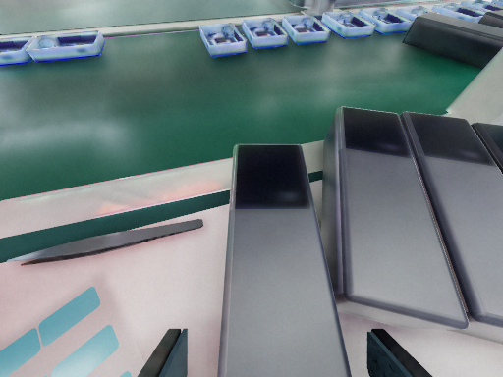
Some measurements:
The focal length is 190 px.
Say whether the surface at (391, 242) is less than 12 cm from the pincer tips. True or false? true
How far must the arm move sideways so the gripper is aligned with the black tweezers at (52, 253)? left by 15 cm
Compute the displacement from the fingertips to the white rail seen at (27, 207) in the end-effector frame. left by 21 cm / up by 6 cm / forward by 8 cm
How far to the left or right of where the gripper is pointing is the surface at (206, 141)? left by 6 cm
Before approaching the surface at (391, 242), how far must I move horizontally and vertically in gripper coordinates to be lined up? right by 7 cm / up by 4 cm
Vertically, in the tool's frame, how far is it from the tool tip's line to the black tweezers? up by 3 cm
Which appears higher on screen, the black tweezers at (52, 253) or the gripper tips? the black tweezers at (52, 253)
